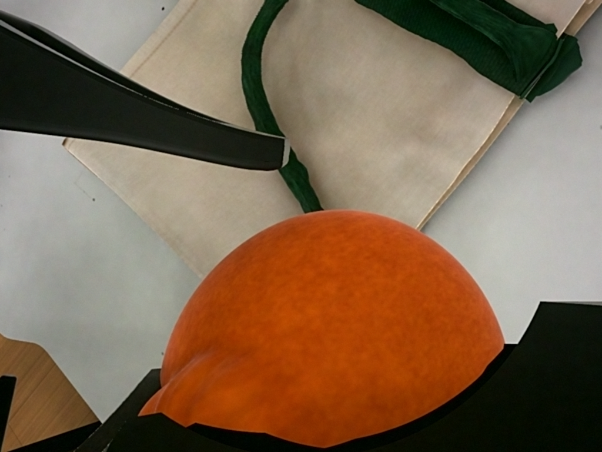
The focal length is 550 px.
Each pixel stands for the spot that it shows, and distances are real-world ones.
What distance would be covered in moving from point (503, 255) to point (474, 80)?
0.106 meters

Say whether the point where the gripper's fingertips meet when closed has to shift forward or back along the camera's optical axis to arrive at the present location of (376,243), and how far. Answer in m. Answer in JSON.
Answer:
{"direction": "back", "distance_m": 0.018}

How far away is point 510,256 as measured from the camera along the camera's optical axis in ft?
1.094

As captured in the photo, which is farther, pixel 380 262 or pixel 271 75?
pixel 271 75

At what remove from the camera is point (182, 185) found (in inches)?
14.48

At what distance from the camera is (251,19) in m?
0.400

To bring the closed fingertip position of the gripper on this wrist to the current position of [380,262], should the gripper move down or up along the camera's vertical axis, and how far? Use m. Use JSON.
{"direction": "up", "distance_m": 0.034}

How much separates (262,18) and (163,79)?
8.8cm

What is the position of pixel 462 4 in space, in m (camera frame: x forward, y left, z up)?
(0.316, -0.092, 0.126)

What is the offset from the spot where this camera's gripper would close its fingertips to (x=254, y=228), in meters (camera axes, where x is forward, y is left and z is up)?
(0.214, 0.037, 0.040)

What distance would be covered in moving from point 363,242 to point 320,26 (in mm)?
296

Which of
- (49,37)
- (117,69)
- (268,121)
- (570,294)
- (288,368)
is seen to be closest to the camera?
(288,368)

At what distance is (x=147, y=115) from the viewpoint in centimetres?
10.9

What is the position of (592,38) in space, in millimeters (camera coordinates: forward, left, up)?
(327, -172, 110)

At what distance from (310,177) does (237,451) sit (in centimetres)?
34.5

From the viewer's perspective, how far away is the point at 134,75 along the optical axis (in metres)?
0.402

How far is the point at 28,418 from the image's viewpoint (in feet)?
4.668

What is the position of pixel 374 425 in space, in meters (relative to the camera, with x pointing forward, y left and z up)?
(0.095, -0.012, -0.034)

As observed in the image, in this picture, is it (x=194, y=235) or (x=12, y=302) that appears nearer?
(x=194, y=235)

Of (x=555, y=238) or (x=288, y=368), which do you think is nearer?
(x=288, y=368)

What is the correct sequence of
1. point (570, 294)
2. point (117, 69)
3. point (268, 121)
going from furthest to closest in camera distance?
point (117, 69) → point (268, 121) → point (570, 294)

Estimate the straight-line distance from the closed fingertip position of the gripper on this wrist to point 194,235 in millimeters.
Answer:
229

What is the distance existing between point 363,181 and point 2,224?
0.339 metres

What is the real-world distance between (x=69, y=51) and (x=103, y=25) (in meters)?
0.374

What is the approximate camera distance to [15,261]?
19.03 inches

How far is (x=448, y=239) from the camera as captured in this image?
0.348 metres

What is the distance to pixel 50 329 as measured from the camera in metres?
0.462
